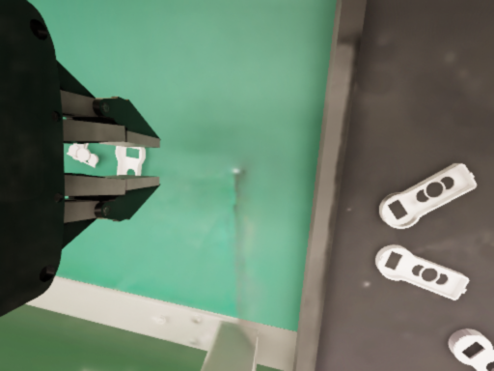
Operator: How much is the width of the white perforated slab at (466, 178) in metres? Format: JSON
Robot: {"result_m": 0.020}
